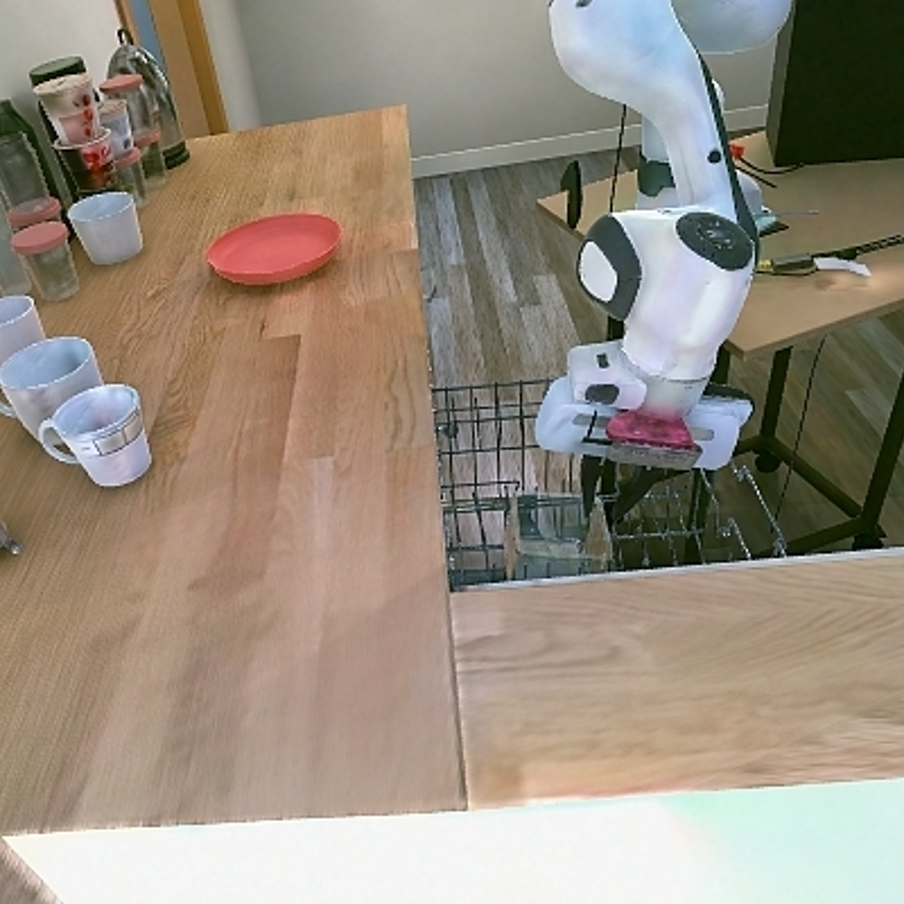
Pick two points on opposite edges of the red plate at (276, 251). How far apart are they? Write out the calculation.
Real size ≈ 19.4 cm
Edge pixels: (208, 262), (341, 235)
Apparent size = sqrt((341 - 208)^2 + (262 - 235)^2) = 136 px
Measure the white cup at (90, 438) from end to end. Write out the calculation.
Real size ≈ 10.3 cm
Edge pixels: (45, 448), (144, 428)
Apparent size = sqrt((144 - 45)^2 + (448 - 428)^2) = 101 px
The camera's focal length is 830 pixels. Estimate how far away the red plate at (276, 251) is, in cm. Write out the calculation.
Depth = focal length * real size / apparent size = 830 * 19.4 / 136 = 118.4 cm
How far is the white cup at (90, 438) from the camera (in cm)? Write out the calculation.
Depth = focal length * real size / apparent size = 830 * 10.3 / 101 = 84.6 cm
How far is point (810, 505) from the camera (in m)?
1.875
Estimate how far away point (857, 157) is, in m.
1.412
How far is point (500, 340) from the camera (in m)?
2.640
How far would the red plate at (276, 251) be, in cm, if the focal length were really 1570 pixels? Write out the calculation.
Depth = focal length * real size / apparent size = 1570 * 19.4 / 136 = 224.0 cm
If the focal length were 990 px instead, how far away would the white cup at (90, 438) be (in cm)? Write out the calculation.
Depth = focal length * real size / apparent size = 990 * 10.3 / 101 = 101.0 cm
